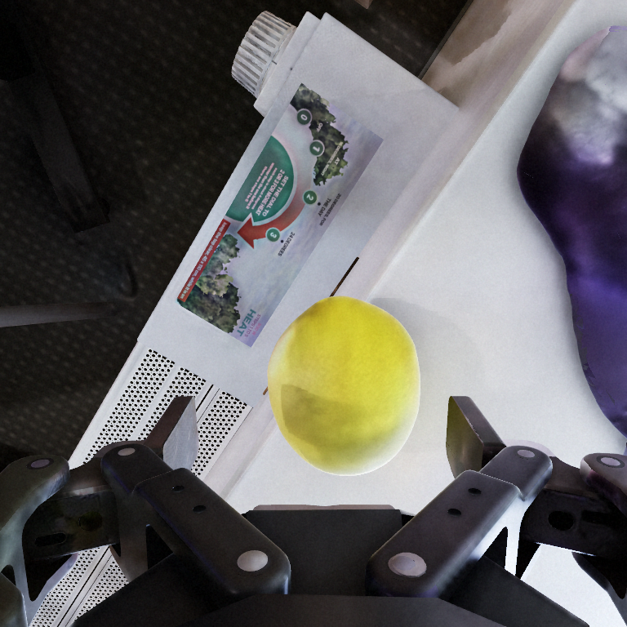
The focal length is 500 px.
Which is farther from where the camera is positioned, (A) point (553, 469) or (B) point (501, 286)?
(B) point (501, 286)

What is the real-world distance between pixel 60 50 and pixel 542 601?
112.2cm

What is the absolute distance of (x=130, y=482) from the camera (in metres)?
0.108

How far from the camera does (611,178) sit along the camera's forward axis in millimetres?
199

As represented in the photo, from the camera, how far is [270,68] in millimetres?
384

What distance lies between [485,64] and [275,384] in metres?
0.322

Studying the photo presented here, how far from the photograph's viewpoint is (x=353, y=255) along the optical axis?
1.338 ft

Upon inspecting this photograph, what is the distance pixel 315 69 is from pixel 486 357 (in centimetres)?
25.2

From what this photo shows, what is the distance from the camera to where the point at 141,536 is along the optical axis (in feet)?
0.332

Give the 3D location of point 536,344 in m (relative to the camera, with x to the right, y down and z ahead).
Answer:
(0.112, 0.015, 0.248)

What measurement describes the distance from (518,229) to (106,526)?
0.676 feet

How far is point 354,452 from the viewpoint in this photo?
0.654 ft

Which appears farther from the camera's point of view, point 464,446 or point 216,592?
point 464,446

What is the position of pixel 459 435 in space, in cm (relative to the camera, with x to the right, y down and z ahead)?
(4.5, 3.7, 15.2)

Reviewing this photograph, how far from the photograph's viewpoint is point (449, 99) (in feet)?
1.459

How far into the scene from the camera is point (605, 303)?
223mm

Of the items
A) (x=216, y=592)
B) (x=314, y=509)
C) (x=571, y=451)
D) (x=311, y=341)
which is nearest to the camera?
(x=216, y=592)

